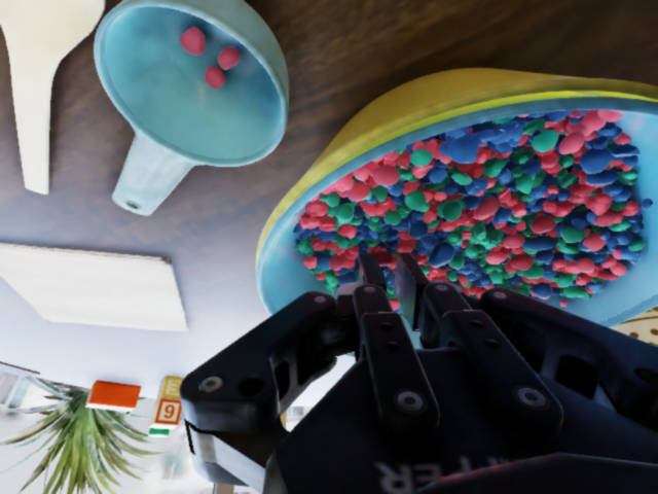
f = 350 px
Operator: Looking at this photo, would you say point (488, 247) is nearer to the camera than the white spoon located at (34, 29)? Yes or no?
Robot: no
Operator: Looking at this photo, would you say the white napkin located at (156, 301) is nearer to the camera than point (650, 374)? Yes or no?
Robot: no
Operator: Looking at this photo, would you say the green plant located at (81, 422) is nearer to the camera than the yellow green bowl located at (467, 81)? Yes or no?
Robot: no
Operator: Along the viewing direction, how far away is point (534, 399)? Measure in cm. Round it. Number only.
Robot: 7
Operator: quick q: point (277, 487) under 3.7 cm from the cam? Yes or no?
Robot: no
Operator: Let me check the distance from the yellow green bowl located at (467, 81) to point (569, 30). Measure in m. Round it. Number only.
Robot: 0.07
